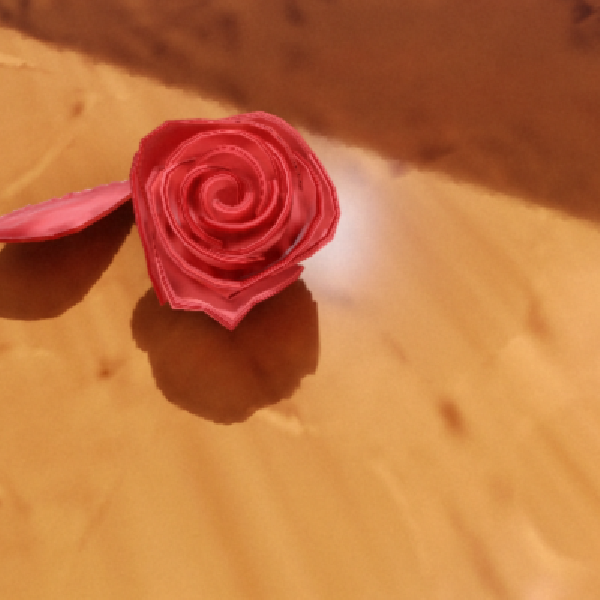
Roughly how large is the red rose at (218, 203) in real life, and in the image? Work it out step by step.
Real size ≈ 3.1 cm
Edge pixels: (160, 126), (283, 288)
Size in the image = sqrt((283 - 160)^2 + (288 - 126)^2) = 203 px
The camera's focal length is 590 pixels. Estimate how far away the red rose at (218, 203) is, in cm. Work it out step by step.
Distance from the camera = focal length * real size / size in the image = 590 * 3.1 / 203 = 9.0 cm
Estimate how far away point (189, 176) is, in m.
0.087
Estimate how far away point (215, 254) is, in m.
0.085
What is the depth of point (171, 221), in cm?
8.6
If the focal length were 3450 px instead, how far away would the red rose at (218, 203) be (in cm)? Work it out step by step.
Distance from the camera = focal length * real size / size in the image = 3450 * 3.1 / 203 = 52.7 cm
